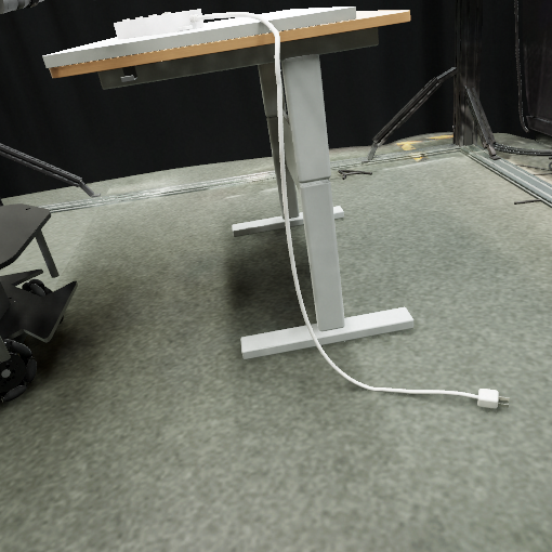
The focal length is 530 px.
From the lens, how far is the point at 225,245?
1754 millimetres

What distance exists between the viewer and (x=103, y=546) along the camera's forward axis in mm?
778

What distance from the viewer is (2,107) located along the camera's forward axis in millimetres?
2600

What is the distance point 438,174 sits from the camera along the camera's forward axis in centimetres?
207.0

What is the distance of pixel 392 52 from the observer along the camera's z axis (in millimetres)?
2492

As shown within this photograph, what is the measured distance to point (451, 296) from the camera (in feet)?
4.124

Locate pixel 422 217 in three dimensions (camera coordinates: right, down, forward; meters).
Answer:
(0.481, -0.192, 1.718)

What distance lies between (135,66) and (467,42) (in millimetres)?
1686

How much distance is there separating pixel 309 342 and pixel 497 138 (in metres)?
1.758

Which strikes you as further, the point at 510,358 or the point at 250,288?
the point at 250,288

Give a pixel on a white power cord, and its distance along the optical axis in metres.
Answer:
(488, 402), 0.894 metres

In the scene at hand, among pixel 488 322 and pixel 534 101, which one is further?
pixel 534 101

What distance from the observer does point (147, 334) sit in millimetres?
1312

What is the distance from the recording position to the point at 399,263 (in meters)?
1.449

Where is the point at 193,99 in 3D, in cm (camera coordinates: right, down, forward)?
(-40.3, -86.3, 264.0)

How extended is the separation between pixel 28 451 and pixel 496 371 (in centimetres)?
90.3

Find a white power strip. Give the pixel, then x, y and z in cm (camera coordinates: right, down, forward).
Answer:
[169,21], at (-18.9, -45.2, 96.8)

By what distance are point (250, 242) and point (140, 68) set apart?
89.1cm

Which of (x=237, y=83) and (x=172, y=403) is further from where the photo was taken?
(x=237, y=83)
